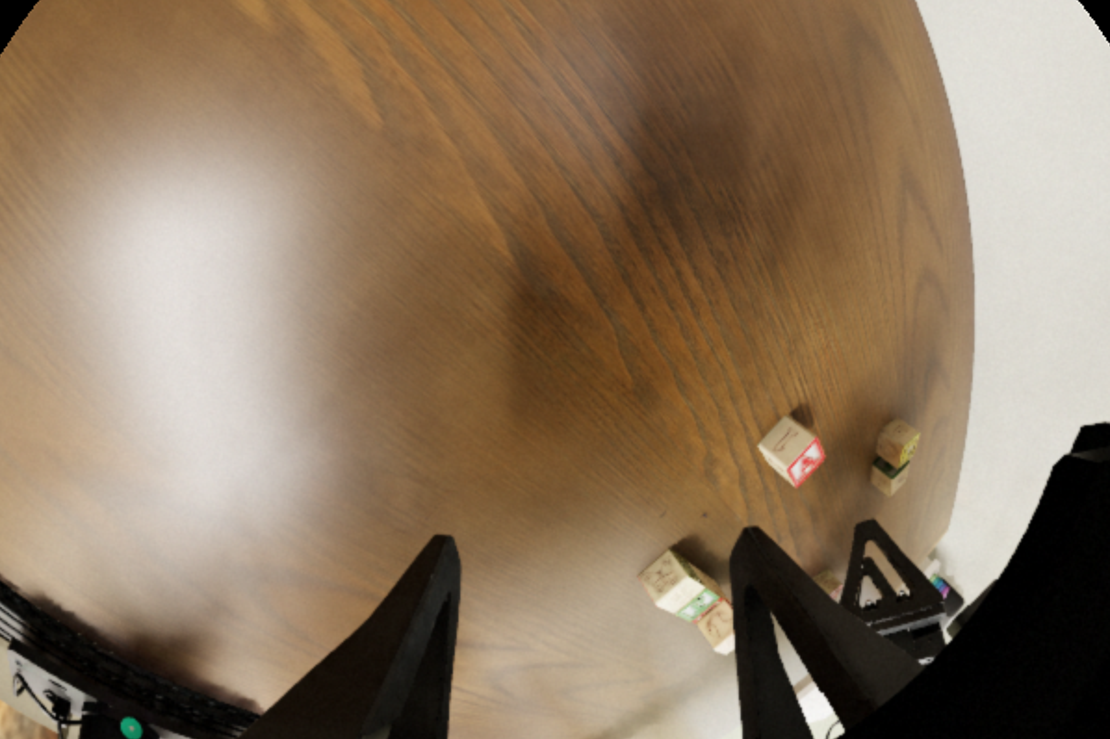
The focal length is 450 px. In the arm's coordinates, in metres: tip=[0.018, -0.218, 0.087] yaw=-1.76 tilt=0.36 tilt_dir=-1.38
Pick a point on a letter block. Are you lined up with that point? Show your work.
Letter block: at (782, 440)
Spot straight below the gripper: (501, 373)
Gap right in the picture ~ 0.174 m
Gap up in the picture ~ -0.068 m
Picture right, in the arm's axes = (cos(yaw), sin(yaw)) = (cos(-1.76), sin(-1.76)) = (-0.188, -0.982)
Picture up, in the arm's axes = (-sin(yaw), cos(yaw)) = (0.982, -0.188)
Move = gap right * picture right + gap up * picture up = 0.174 * (-0.188, -0.982) + (-0.068) * (0.982, -0.188) = (-0.099, -0.158) m
New position = tip + move = (0.018, -0.218) + (-0.099, -0.158) = (-0.081, -0.376) m
Distance to move = sqrt((-0.099)**2 + (-0.158)**2) = 0.186 m
Lined up (within 0.02 m)? 0.186 >= 0.02, so no
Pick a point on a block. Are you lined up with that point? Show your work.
Block: at (671, 572)
Spot straight below the gripper: (501, 373)
Gap right in the picture ~ 0.100 m
Gap up in the picture ~ -0.155 m
Picture right, in the arm's axes = (cos(yaw), sin(yaw)) = (cos(-1.76), sin(-1.76)) = (-0.188, -0.982)
Picture up, in the arm's axes = (-sin(yaw), cos(yaw)) = (0.982, -0.188)
Move = gap right * picture right + gap up * picture up = 0.100 * (-0.188, -0.982) + (-0.155) * (0.982, -0.188) = (-0.171, -0.069) m
New position = tip + move = (0.018, -0.218) + (-0.171, -0.069) = (-0.153, -0.287) m
Distance to move = sqrt((-0.171)**2 + (-0.069)**2) = 0.184 m
Lined up (within 0.02 m)? 0.184 >= 0.02, so no
